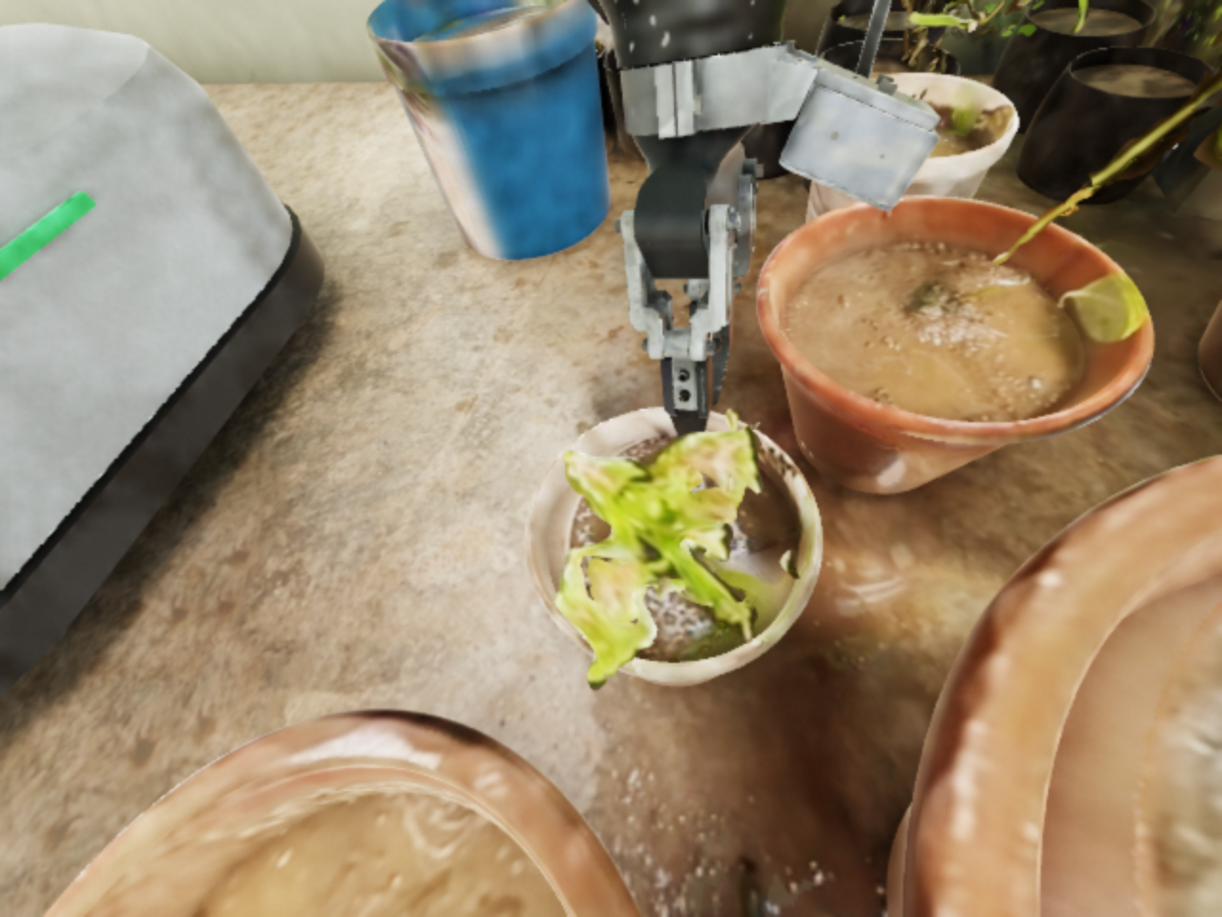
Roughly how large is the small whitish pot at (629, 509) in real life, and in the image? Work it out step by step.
True span ≈ 13.6 cm
Opposite edges: (544, 608), (803, 478)
Apparent span = √((803 - 544)² + (608 - 478)²) = 290 px
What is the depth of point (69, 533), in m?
0.335
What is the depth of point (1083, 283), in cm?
29.0
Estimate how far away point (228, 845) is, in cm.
18.4
